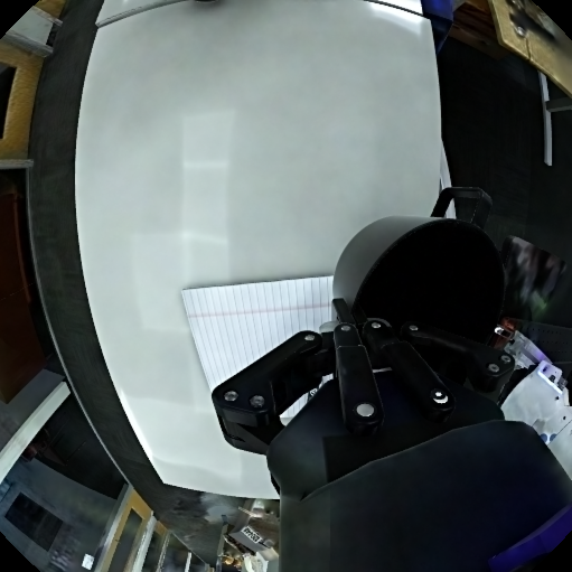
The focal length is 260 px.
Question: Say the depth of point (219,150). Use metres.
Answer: 0.243 m.

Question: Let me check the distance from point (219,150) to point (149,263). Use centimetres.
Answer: 15.6 cm.

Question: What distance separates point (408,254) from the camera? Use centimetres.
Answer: 21.8 cm.

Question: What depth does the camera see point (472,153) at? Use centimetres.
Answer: 113.0 cm.

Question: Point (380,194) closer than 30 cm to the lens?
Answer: Yes.

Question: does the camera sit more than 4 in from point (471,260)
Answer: Yes.

